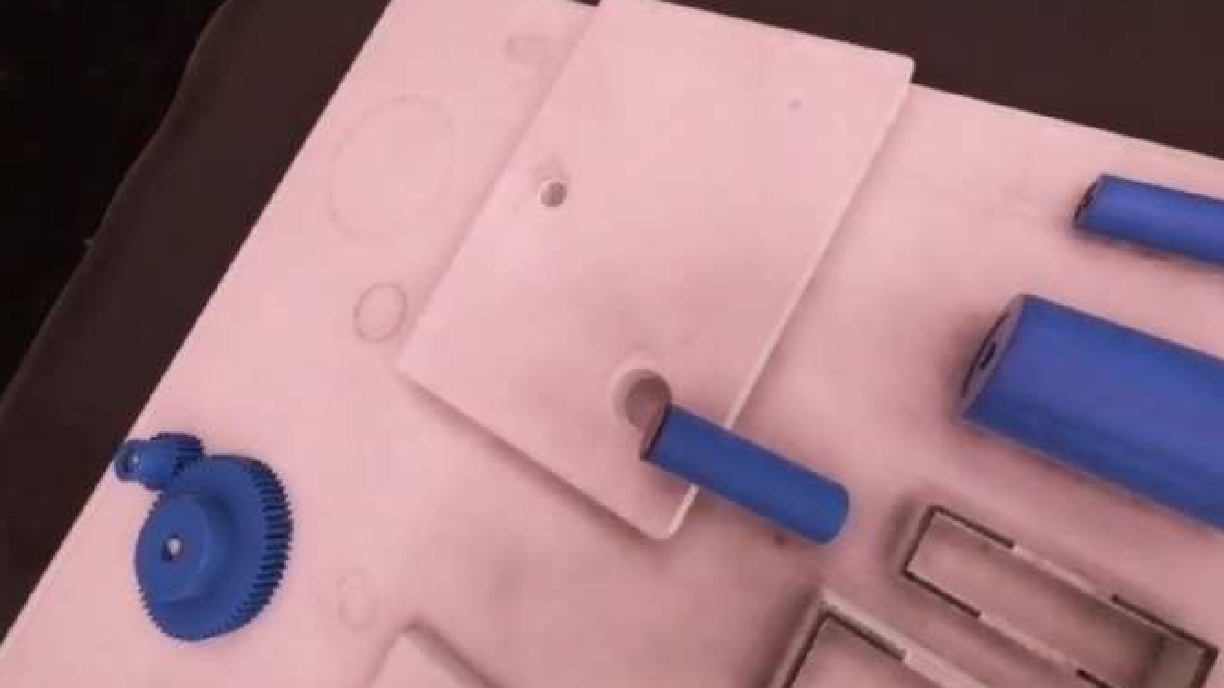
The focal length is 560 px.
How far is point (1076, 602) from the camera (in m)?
0.13
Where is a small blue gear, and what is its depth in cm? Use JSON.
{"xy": [158, 461], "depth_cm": 20.7}
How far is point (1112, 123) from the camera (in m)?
0.15
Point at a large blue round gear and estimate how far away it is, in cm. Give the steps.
Pixel: (244, 542)
Endpoints: (213, 455), (213, 636)
Span in pixels = 636 - 455 = 181 px
Physical span: about 6.1 cm
Distance = focal length * physical span / span in pixels = 560 * 6.1 / 181 = 18.9 cm
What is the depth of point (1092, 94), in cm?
15.9
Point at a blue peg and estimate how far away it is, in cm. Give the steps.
Pixel: (819, 512)
Endpoints: (647, 427), (845, 521)
Span in pixels = sqrt((845 - 647)^2 + (521 - 427)^2) = 219 px
Physical span: about 5.2 cm
Distance = focal length * physical span / span in pixels = 560 * 5.2 / 219 = 13.3 cm
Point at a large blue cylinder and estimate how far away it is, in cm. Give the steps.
Pixel: (1107, 384)
Endpoints: (1148, 501), (1200, 350)
Span in pixels = sqrt((1200 - 1148)^2 + (501 - 350)^2) = 160 px
Physical span: about 3.2 cm
Distance = focal length * physical span / span in pixels = 560 * 3.2 / 160 = 11.2 cm
